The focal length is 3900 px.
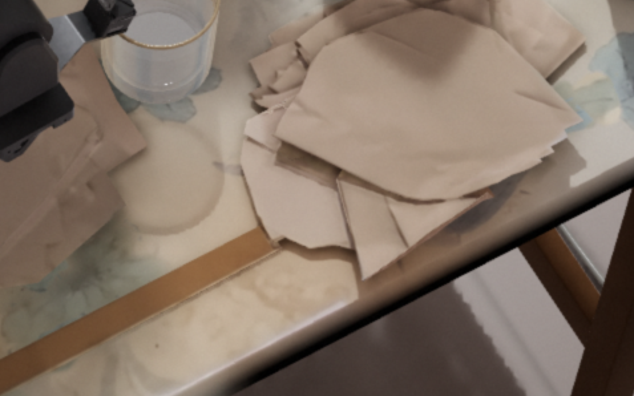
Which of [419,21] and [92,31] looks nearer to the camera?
[92,31]

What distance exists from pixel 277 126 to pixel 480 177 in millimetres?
155

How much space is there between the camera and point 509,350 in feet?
12.044

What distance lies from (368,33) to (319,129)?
8.8 cm

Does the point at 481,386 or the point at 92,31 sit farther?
the point at 481,386

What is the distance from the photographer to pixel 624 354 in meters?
3.394

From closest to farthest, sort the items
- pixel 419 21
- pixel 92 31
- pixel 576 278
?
pixel 92 31
pixel 419 21
pixel 576 278

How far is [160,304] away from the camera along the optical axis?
2.789m

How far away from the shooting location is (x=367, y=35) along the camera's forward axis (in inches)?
113.18

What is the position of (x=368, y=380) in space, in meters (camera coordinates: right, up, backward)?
(0.048, -0.171, -3.649)

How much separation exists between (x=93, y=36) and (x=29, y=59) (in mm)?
107

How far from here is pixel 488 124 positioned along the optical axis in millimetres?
2848

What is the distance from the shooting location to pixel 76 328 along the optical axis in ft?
9.110

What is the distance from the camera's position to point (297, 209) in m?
2.824

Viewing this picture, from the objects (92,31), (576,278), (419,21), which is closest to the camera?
(92,31)

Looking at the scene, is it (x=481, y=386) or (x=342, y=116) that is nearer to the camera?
(x=342, y=116)

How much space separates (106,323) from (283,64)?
0.807 feet

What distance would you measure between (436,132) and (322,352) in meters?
0.843

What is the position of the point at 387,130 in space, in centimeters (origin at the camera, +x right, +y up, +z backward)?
(5.1, 4.9, -284.0)

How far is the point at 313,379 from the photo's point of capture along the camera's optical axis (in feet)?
11.961

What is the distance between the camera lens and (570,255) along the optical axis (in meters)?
3.462

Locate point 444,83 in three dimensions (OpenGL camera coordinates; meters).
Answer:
(0.094, 0.084, -2.861)

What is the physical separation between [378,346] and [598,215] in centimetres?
25.6
